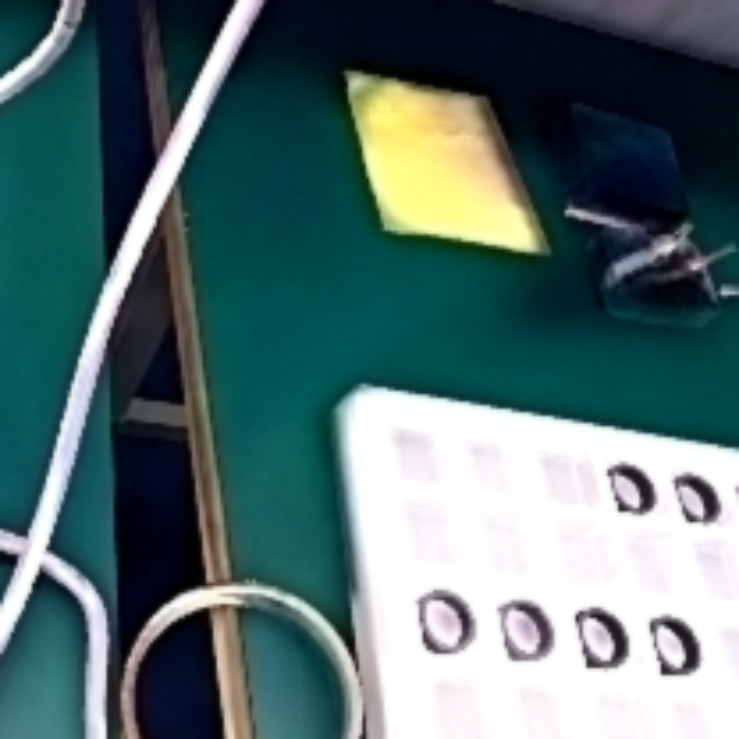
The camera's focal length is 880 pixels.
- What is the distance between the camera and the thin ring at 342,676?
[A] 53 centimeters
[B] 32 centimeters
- [B]
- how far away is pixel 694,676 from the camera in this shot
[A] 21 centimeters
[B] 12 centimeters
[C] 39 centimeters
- [C]
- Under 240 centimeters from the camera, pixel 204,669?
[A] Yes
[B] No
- [A]
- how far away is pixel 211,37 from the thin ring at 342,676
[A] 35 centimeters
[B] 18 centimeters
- [A]
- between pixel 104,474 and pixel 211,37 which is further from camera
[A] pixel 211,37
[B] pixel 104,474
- [A]
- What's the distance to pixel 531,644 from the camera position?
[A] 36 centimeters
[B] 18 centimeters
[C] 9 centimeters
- [A]
